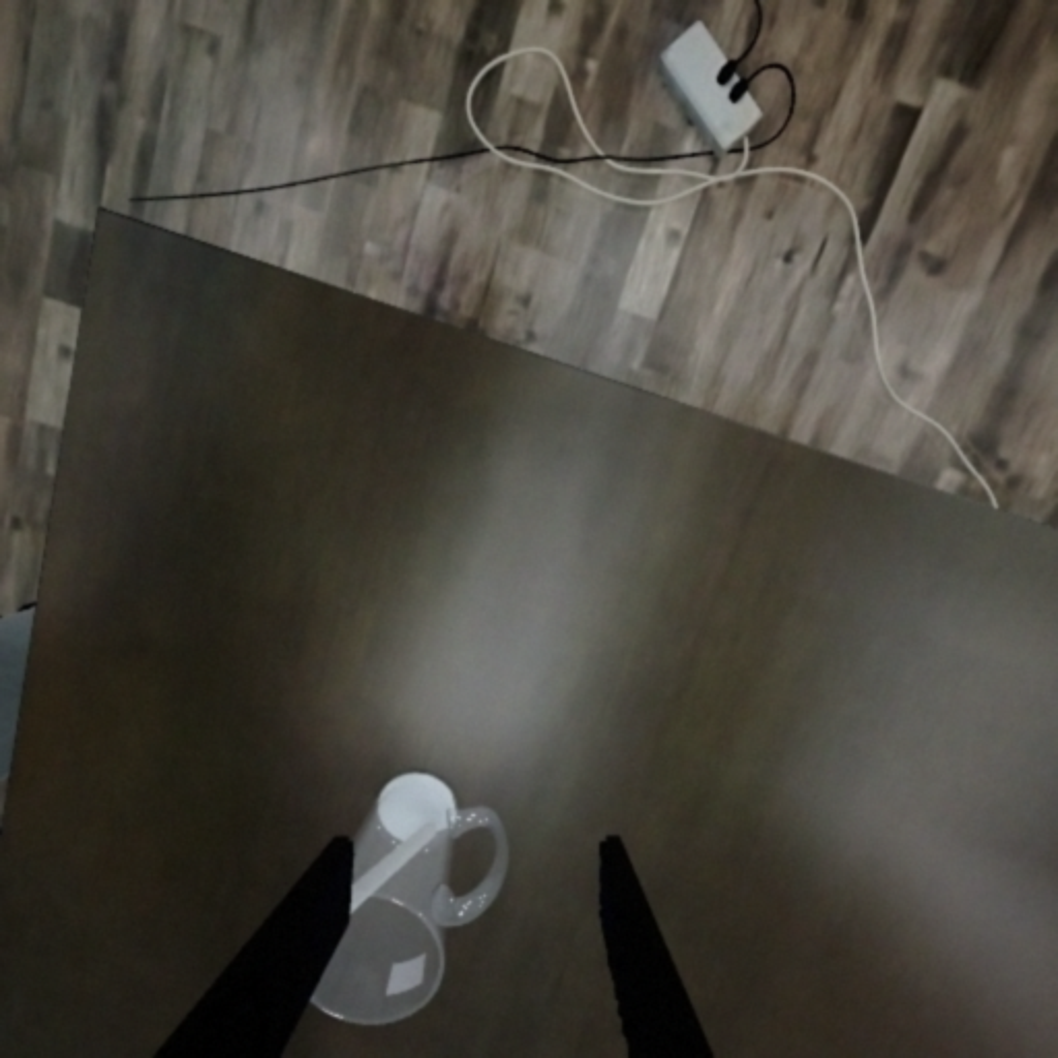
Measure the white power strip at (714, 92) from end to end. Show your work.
Real span ~ 24.3 cm
Endpoints: (677, 39), (744, 136)
Apparent span = sqrt((744 - 677)**2 + (136 - 39)**2) = 118 px
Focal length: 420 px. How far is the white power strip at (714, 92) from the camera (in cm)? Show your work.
Depth = focal length * real span / apparent span = 420 * 24.3 / 118 = 86.5 cm
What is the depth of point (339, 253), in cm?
99.0
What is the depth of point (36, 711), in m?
0.316
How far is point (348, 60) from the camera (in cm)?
93.5
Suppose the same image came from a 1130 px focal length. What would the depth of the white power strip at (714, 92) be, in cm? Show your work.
Depth = focal length * real span / apparent span = 1130 * 24.3 / 118 = 232.7 cm
